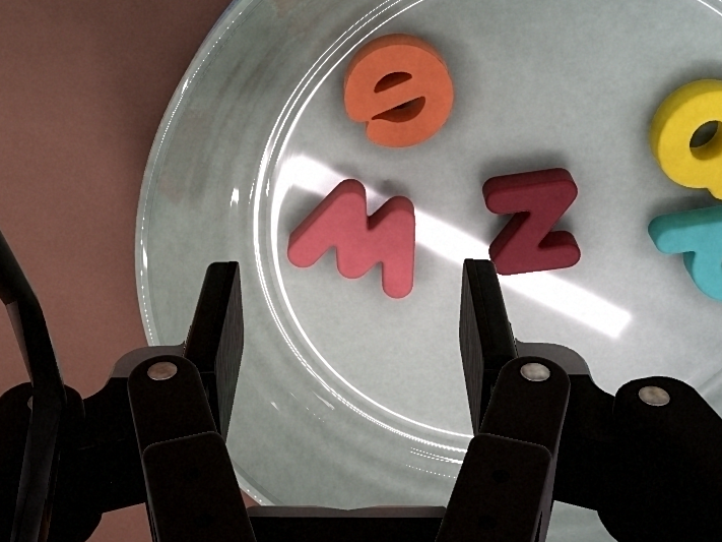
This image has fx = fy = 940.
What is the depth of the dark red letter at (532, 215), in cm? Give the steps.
Real span ≈ 2.6 cm
Edge pixels: (528, 172), (538, 271)
Apparent span = sqrt((538 - 528)^2 + (271 - 172)^2) = 100 px
Depth = focal length * real span / apparent span = 940 * 2.6 / 100 = 24.4 cm
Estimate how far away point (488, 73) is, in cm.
22.4
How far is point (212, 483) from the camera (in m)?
0.128
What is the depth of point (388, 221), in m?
0.233
